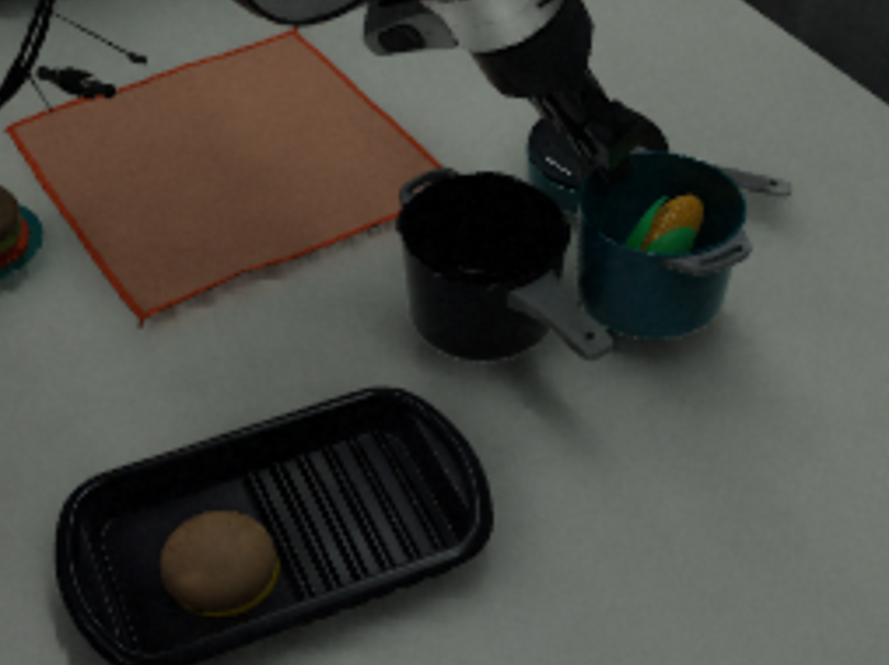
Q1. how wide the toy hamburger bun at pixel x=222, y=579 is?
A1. 7 cm

